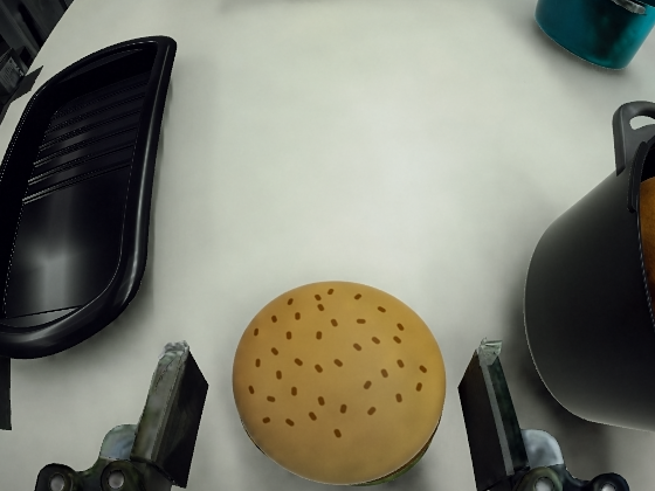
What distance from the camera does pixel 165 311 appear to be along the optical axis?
0.568 feet

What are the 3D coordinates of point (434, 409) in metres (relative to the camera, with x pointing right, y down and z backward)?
(0.030, 0.046, -0.093)

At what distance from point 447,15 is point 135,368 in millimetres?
353

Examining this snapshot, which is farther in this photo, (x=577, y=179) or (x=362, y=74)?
(x=362, y=74)

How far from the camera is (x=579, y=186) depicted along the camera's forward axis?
18.6 cm

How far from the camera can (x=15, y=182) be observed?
0.20 m

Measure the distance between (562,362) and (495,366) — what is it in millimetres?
45

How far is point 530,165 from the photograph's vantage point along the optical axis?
0.20m

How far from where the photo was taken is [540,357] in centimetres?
12.5

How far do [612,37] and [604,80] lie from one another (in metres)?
0.04

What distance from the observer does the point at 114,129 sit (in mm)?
234

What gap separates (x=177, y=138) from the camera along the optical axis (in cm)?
22.3

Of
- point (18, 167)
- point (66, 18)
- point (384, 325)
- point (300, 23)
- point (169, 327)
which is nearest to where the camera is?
point (384, 325)

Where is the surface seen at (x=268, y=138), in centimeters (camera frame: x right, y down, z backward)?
(-3.6, -6.5, -21.5)

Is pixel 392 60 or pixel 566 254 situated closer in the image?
pixel 566 254

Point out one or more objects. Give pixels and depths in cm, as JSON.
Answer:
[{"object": "black saucepan", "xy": [571, 281], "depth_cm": 10.5}, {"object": "toy hamburger", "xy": [331, 395], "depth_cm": 8.9}, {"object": "teal pot", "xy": [577, 21], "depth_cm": 21.0}, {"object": "black baking pan", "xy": [94, 122], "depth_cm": 24.1}]

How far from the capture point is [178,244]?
7.44 inches

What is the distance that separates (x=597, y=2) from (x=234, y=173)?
11.85 inches
